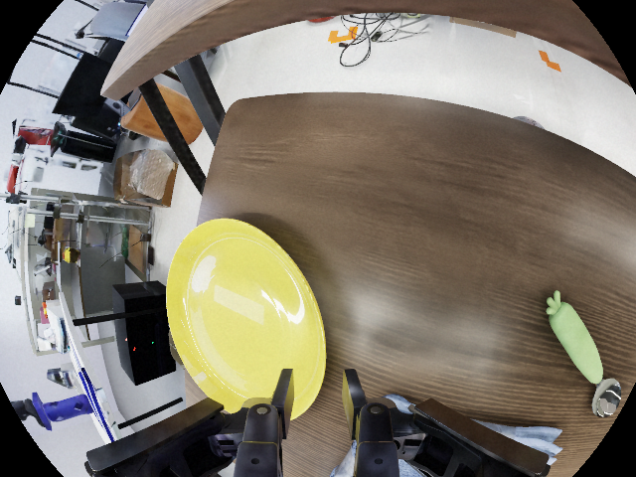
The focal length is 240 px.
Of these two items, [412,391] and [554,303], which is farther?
[412,391]

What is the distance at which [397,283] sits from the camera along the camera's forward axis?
0.146m

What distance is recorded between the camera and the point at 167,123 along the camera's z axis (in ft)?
0.541

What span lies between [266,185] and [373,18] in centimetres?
129.8

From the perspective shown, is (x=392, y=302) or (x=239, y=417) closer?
(x=239, y=417)

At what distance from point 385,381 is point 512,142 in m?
0.186

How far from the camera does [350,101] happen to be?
0.529ft

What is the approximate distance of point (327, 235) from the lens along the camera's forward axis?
0.547 feet

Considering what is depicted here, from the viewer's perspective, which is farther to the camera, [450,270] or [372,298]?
[372,298]

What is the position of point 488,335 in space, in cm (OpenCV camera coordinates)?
(11.0, 6.2, 11.9)

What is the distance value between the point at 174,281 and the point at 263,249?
0.120 meters

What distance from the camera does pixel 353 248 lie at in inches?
6.25

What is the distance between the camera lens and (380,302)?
150mm

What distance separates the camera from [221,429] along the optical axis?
0.064 meters

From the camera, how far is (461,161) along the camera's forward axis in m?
0.129

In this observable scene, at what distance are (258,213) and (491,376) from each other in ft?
0.708

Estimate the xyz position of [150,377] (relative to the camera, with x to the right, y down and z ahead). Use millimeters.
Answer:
(-1128, 934, 1151)
